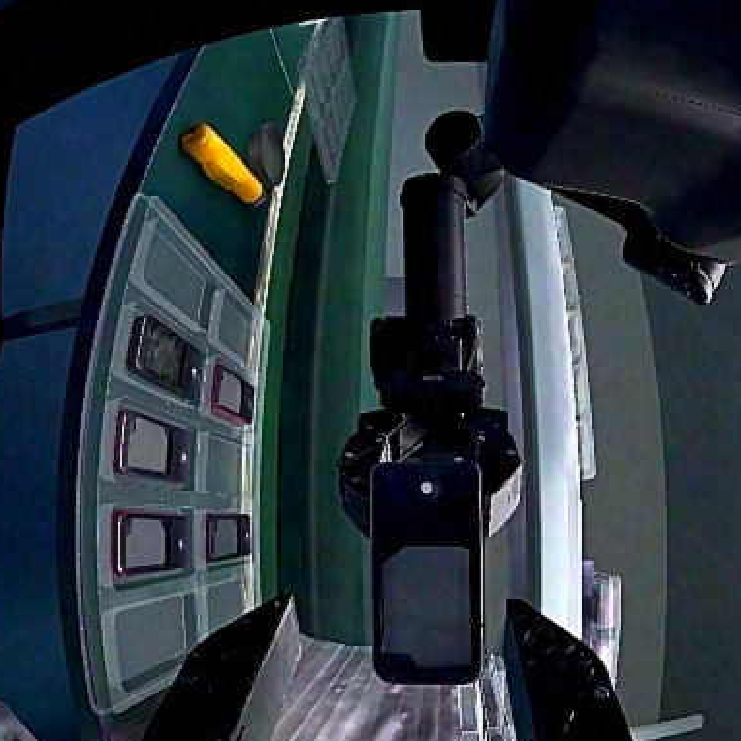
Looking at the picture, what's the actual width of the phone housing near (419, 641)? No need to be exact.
Somewhere near 5 cm.
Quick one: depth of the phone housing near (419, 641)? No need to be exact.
Somewhere near 20 cm.
